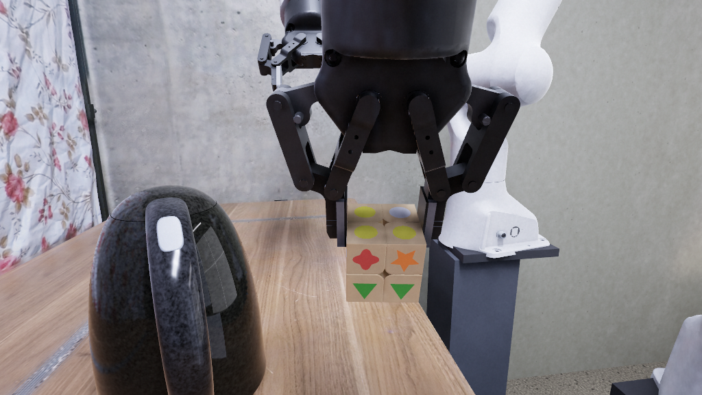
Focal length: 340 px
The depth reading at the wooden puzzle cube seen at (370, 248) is 21.1 centimetres.
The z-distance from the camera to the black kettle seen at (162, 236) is 25.3 centimetres.
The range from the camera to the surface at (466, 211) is 68.8 centimetres.
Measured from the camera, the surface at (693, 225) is 145.0 centimetres away.
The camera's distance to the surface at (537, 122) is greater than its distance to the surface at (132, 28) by 23.7 centimetres.
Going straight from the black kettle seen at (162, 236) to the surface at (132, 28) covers 105.5 centimetres.
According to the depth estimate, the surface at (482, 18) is 114.0 centimetres from the camera.
